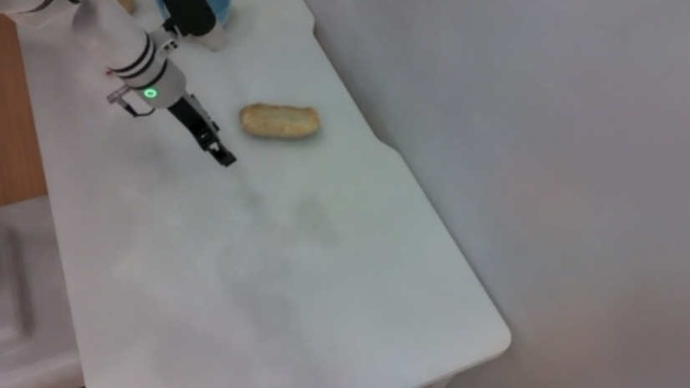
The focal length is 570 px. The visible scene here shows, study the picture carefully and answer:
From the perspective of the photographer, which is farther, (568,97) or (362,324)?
(362,324)

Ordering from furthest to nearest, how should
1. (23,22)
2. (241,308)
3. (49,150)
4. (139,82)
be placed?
(49,150), (241,308), (139,82), (23,22)

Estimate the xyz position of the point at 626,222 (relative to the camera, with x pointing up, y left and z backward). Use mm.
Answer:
(-31, -297, -623)

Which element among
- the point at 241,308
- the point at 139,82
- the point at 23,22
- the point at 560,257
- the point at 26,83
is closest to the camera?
the point at 23,22

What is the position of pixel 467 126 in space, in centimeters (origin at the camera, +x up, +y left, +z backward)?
(9.8, -17.6, -84.5)

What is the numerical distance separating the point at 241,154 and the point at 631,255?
0.64 meters

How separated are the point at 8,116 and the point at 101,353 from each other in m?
1.51

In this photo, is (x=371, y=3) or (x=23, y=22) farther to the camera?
(x=371, y=3)

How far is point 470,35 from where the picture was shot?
0.78m

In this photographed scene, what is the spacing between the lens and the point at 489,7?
734 mm

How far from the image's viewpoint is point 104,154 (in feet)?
3.21

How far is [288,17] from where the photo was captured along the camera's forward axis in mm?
1264

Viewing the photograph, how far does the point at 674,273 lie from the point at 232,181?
2.168 ft

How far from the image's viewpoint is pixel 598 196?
649 mm

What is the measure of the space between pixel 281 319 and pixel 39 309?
704 millimetres

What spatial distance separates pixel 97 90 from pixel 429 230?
669mm

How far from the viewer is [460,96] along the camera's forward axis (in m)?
0.84

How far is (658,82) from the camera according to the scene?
547 mm

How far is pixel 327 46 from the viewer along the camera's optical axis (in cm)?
125.1

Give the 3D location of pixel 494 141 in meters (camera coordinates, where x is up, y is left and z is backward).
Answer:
(0.071, -0.203, -0.796)

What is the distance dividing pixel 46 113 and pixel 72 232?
272 mm

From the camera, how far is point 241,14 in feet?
4.10

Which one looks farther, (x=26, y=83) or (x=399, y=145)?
(x=26, y=83)
